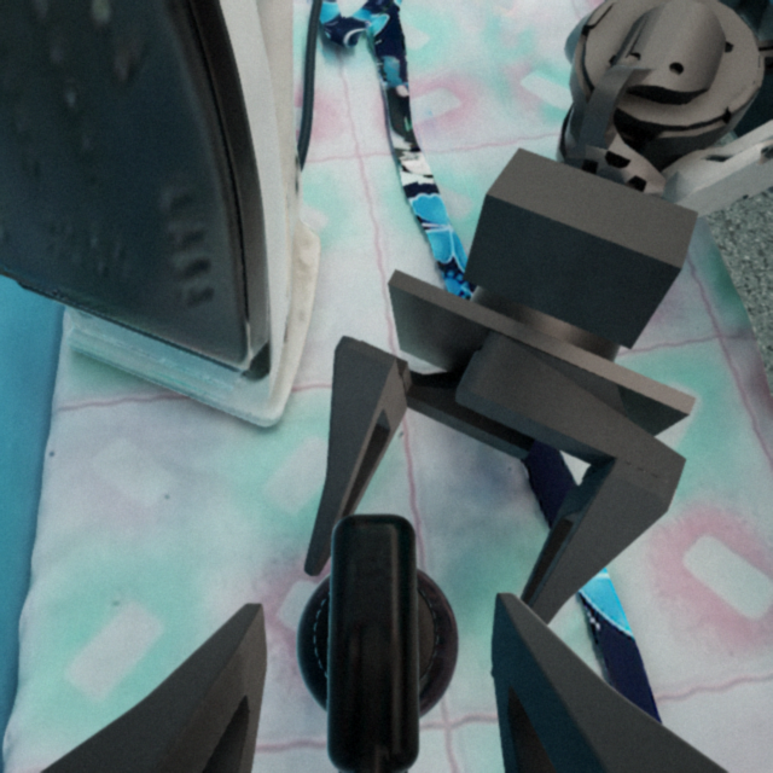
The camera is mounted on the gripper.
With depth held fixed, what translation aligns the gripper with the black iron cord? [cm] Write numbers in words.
five centimetres left and seven centimetres up
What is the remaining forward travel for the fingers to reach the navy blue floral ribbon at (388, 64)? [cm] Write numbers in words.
thirty-seven centimetres
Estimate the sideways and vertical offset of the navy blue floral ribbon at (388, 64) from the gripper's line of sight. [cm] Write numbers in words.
zero centimetres right and twelve centimetres up
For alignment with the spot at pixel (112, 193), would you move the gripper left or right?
left
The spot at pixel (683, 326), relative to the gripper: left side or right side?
right
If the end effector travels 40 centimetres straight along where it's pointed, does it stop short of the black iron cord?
no
